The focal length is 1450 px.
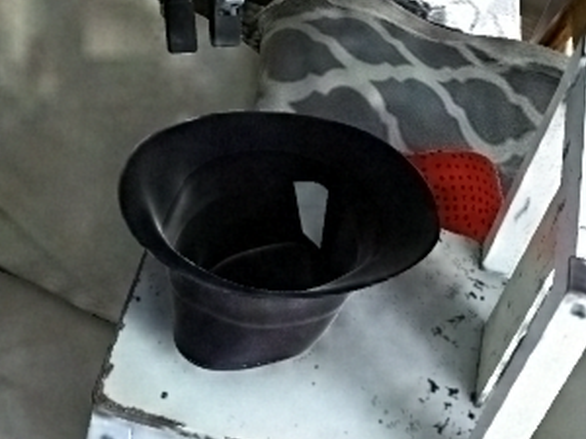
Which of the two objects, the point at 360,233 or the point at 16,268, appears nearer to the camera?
the point at 360,233

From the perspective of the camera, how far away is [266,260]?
1128mm

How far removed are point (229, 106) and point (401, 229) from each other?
392mm

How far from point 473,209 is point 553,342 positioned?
413mm

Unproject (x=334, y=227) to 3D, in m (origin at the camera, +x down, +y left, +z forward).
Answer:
(0.006, -0.033, 1.163)

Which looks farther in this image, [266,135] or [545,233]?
[266,135]

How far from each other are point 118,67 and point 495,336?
510 millimetres

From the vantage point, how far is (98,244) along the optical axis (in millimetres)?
1410

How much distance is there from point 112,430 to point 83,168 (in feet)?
1.371

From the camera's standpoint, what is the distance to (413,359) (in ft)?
3.685

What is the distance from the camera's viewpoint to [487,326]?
115.0 centimetres

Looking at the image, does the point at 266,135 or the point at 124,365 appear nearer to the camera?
the point at 124,365

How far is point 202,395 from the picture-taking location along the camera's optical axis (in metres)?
1.055

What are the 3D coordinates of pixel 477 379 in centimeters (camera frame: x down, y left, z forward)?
(12.5, -14.3, 112.4)

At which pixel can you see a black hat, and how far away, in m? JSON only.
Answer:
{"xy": [217, 182], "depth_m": 1.107}

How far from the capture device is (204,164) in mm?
1093

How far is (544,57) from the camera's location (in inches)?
59.94

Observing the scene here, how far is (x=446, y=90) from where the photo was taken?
1446mm
